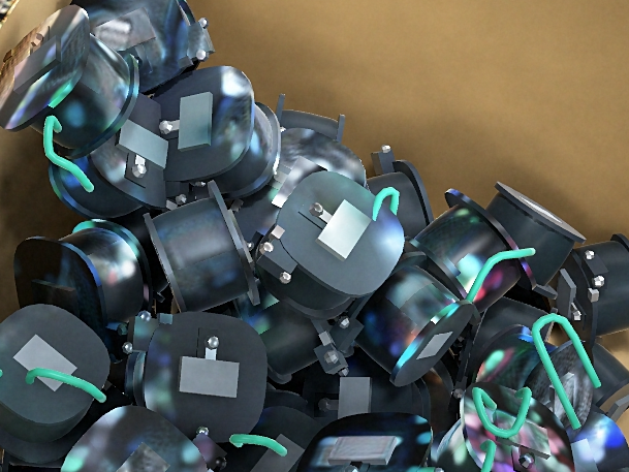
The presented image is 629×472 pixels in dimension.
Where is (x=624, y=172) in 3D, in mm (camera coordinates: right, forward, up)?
(97, 517, 20)

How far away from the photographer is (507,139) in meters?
0.53

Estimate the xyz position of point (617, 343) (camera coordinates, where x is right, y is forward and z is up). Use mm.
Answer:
(103, 565, -37)

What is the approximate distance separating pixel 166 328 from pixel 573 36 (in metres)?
0.14

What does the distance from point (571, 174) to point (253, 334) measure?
13.1 centimetres

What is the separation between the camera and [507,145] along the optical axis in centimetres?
52.7

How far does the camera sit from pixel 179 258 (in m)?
0.45

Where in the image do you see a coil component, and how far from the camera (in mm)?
[315,245], 446 mm

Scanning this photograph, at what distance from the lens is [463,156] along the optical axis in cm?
54.1

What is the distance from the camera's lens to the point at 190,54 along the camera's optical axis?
0.47 metres

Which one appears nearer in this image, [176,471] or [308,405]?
[176,471]

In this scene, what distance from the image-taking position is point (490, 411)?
1.474ft

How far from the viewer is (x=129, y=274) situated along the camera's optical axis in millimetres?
460

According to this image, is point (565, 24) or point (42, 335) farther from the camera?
point (565, 24)

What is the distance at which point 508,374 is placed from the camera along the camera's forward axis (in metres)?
0.47

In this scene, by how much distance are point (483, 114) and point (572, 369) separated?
0.291ft

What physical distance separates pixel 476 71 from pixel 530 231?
0.05 metres
